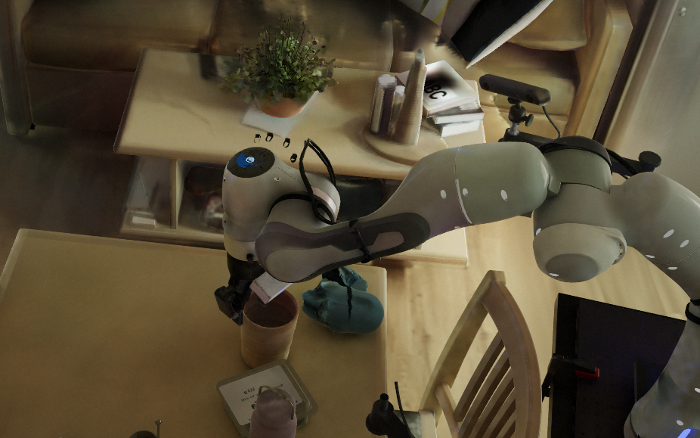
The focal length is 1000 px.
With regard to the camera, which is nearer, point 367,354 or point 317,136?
point 367,354

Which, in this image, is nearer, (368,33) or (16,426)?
(16,426)

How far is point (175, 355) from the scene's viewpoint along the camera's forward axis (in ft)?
6.039

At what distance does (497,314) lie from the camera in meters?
1.922

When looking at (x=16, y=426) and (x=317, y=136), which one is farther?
(x=317, y=136)

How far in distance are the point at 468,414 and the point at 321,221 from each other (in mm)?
738

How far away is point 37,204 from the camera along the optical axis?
3138 mm

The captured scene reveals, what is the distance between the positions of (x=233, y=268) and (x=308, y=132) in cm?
133.4

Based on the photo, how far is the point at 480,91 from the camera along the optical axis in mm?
3320

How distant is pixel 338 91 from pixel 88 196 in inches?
34.51

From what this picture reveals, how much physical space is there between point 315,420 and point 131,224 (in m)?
1.370

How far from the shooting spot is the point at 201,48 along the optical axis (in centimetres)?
321.9

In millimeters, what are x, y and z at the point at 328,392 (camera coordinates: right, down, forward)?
(-39, 316, 1825)

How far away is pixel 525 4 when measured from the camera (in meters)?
3.173

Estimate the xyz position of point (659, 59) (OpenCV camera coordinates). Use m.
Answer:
(0.944, -0.488, 3.116)

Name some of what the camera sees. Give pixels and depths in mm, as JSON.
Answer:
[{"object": "teal cloth", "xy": [363, 310], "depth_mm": 1887}]

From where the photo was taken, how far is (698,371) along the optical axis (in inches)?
62.64

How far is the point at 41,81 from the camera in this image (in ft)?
10.770
